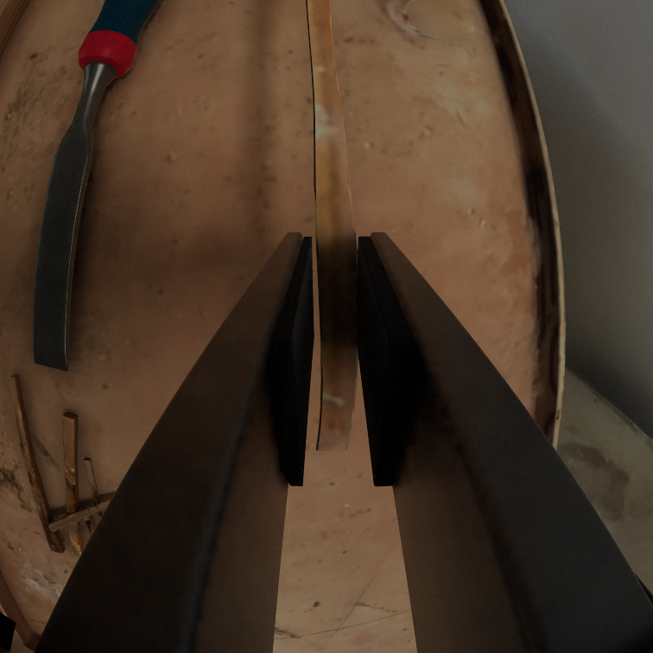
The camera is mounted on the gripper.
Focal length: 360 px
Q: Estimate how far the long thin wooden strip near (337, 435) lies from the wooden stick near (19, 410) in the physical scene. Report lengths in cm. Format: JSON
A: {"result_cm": 15.3}
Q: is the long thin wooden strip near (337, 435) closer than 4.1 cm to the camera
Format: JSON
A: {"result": false}
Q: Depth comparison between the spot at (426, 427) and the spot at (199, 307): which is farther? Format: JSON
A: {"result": "spot at (199, 307)"}
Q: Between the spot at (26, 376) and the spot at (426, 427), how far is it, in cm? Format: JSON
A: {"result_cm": 18.2}
